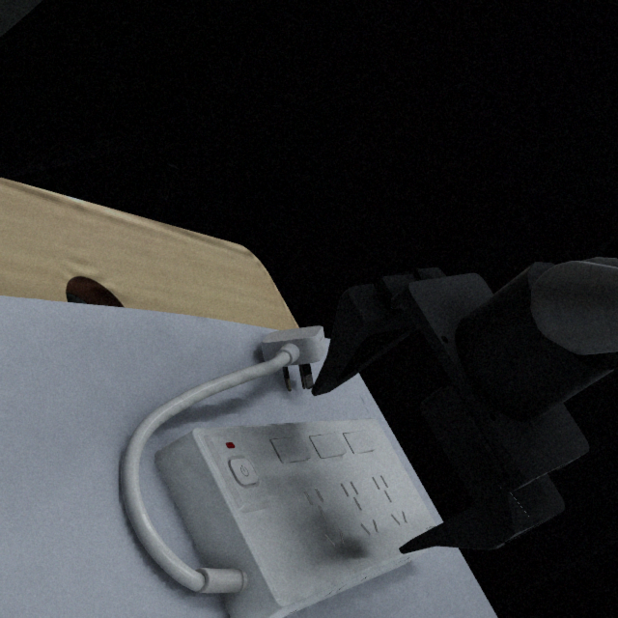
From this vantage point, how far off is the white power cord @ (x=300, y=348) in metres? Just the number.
0.59

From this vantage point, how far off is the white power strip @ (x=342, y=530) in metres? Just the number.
0.50

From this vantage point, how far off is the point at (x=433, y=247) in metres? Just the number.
1.50

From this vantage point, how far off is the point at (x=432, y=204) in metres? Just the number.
1.51

